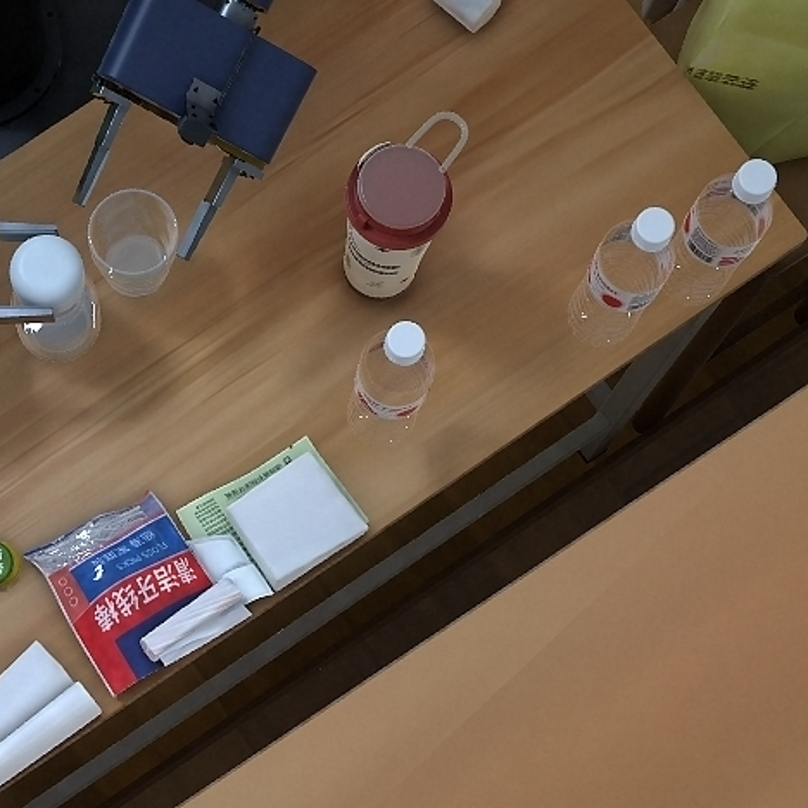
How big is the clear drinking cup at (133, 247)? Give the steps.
True size ~ 9.5 cm
Endpoints: (133, 189), (133, 296)
Size in the image = 296 - 189 = 107 px
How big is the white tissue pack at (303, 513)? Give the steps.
True size ~ 9.4 cm
Endpoints: (247, 550), (338, 490)
Size in the image = sqrt((338 - 247)**2 + (550 - 490)**2) = 109 px
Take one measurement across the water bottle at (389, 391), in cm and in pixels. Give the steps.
True size ~ 6.0 cm
Endpoints: (354, 378), (422, 403)
Size in the image = sqrt((422 - 354)**2 + (403 - 378)**2) = 72 px
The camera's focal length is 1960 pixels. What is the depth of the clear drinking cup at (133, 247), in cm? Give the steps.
Depth = focal length * true size / size in the image = 1960 * 9.5 / 107 = 174.0 cm
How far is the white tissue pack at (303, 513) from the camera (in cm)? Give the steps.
Depth = focal length * true size / size in the image = 1960 * 9.4 / 109 = 169.0 cm
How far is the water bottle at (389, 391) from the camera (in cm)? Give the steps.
Depth = focal length * true size / size in the image = 1960 * 6.0 / 72 = 163.3 cm
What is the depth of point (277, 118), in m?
1.566
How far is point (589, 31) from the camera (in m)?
1.796
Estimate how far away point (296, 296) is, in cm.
176.2
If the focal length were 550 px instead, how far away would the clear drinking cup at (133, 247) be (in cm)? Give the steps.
Depth = focal length * true size / size in the image = 550 * 9.5 / 107 = 48.8 cm
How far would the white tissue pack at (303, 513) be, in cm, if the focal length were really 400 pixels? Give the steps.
Depth = focal length * true size / size in the image = 400 * 9.4 / 109 = 34.5 cm
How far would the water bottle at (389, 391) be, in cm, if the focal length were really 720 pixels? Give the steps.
Depth = focal length * true size / size in the image = 720 * 6.0 / 72 = 60.0 cm
